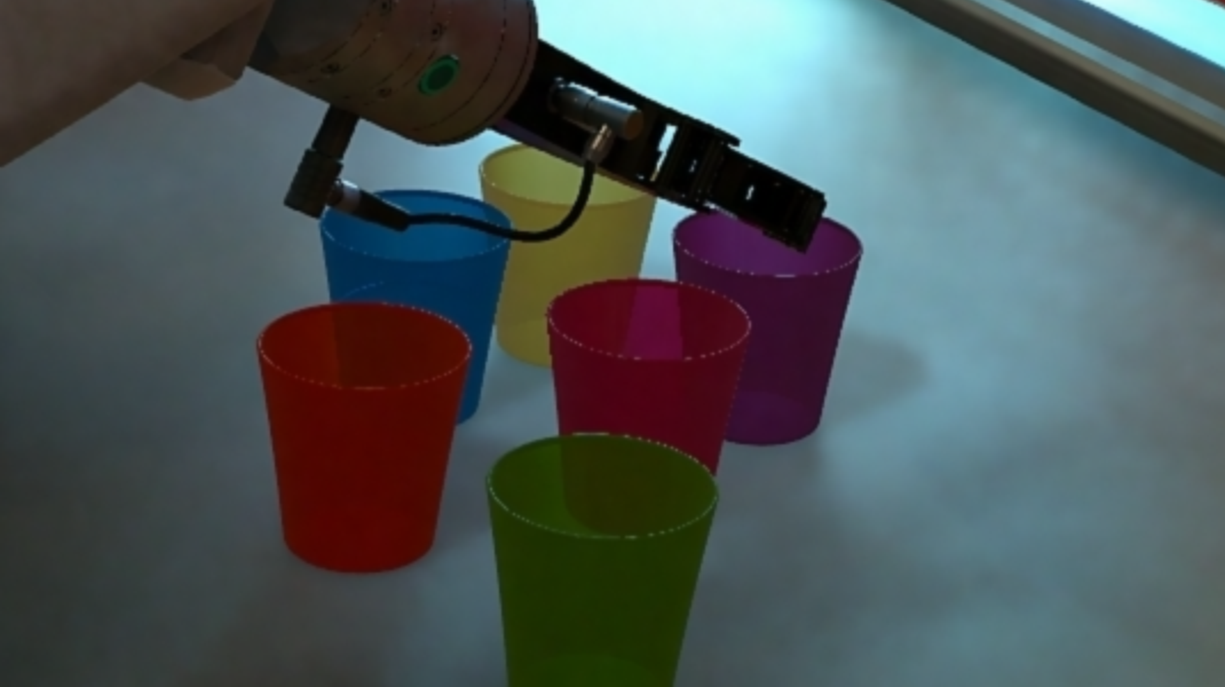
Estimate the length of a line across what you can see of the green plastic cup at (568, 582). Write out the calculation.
True size: about 6.5 cm
Edges: (499, 582), (695, 582)
Size in pixels = 695 - 499 = 196 px
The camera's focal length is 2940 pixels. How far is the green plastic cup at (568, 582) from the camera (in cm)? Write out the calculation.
Depth = focal length * true size / size in pixels = 2940 * 6.5 / 196 = 97.5 cm
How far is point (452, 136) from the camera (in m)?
0.81
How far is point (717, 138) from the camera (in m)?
0.87
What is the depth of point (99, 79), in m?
0.67
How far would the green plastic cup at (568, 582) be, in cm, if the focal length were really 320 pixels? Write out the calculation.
Depth = focal length * true size / size in pixels = 320 * 6.5 / 196 = 10.6 cm
